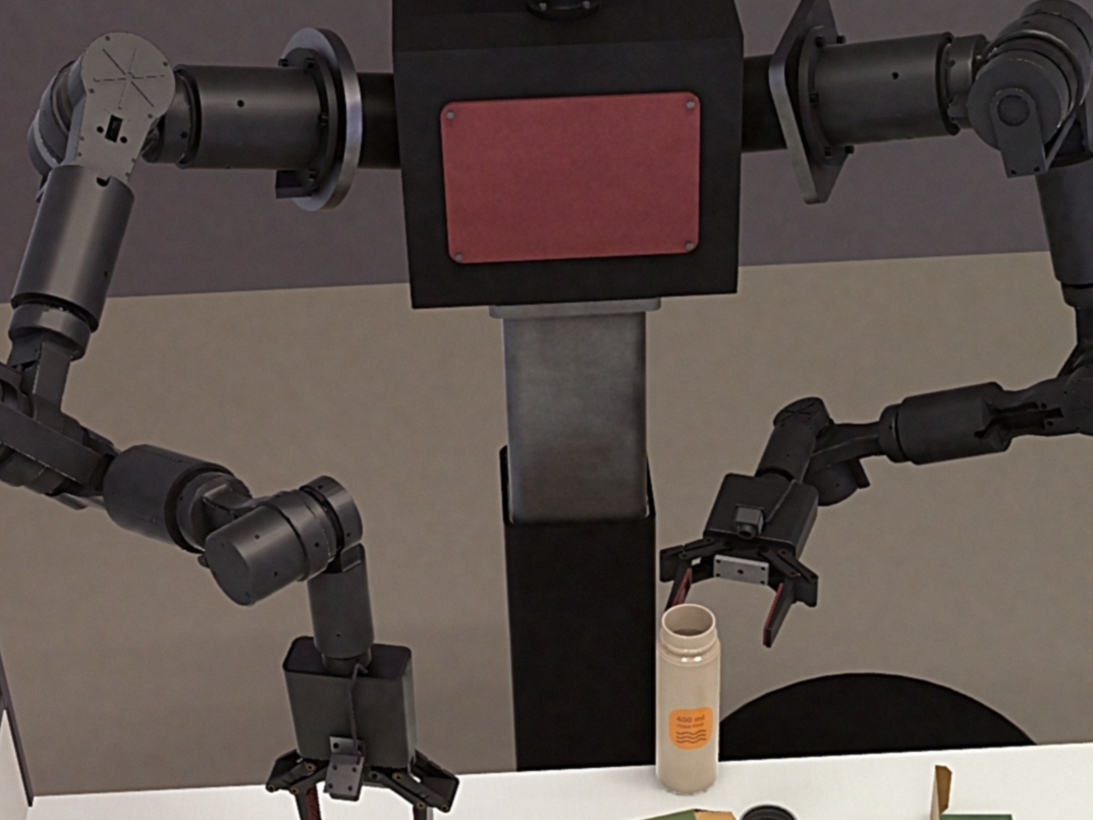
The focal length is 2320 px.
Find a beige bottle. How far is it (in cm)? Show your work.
Position in the image: (694, 739)
Edges: (656, 698), (719, 698)
Span in pixels = 719 - 656 = 63 px
Actual span: about 5.6 cm
Distance = focal length * actual span / span in pixels = 2320 * 5.6 / 63 = 206.2 cm
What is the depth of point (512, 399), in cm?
230.8
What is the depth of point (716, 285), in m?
2.23
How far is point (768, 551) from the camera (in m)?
2.22
